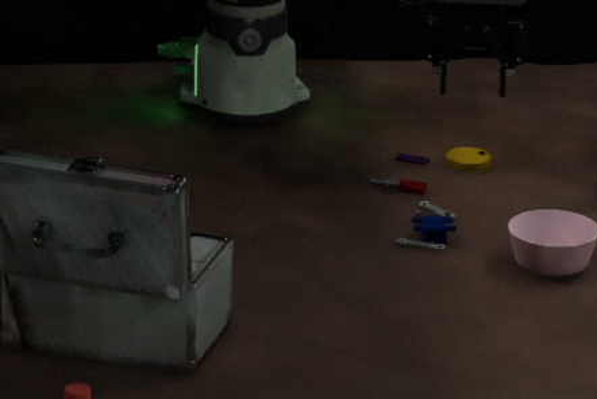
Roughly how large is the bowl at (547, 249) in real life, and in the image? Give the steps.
Real size: about 10.8 cm
Edge pixels: (512, 242), (595, 242)
Size in pixels = 595 - 512 = 83 px
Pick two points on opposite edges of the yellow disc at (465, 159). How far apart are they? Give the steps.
Real size: about 6.2 cm
Edge pixels: (445, 159), (490, 159)
Size in pixels = 490 - 445 = 45 px
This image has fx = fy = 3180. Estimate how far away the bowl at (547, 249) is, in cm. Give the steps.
Distance from the camera = focal length * real size / size in pixels = 3180 * 10.8 / 83 = 413.8 cm
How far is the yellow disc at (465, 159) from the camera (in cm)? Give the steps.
Distance from the camera = focal length * real size / size in pixels = 3180 * 6.2 / 45 = 438.1 cm
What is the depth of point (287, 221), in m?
4.250
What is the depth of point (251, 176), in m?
4.384
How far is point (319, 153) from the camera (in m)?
4.472
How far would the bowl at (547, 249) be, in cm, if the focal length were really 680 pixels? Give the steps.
Distance from the camera = focal length * real size / size in pixels = 680 * 10.8 / 83 = 88.5 cm
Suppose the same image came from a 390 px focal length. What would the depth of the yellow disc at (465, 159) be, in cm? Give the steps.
Distance from the camera = focal length * real size / size in pixels = 390 * 6.2 / 45 = 53.7 cm
